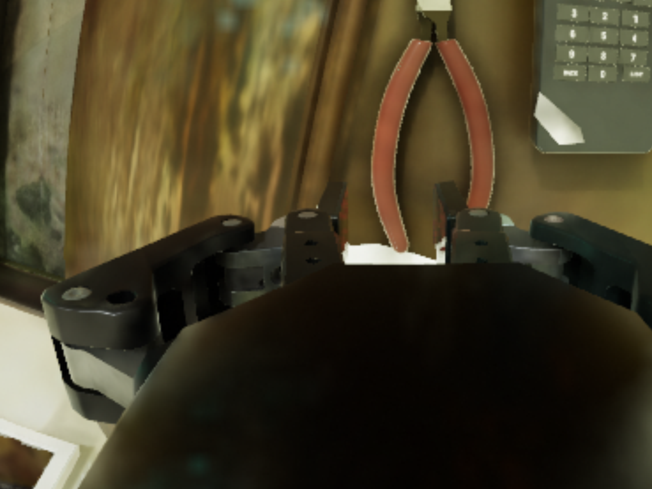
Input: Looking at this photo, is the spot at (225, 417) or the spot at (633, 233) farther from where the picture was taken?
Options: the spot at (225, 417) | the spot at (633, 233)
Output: the spot at (633, 233)
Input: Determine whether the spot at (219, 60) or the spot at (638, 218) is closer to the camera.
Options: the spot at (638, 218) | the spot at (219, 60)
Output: the spot at (638, 218)
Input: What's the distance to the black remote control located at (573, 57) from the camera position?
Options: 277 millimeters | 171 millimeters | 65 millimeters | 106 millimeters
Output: 171 millimeters
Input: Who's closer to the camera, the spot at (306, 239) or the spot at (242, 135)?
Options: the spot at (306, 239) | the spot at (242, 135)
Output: the spot at (306, 239)
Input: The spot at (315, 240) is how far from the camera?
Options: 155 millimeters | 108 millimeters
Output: 108 millimeters
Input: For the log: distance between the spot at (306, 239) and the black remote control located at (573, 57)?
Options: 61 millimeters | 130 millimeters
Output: 130 millimeters
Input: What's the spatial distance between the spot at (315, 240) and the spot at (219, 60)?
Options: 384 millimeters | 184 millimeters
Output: 184 millimeters
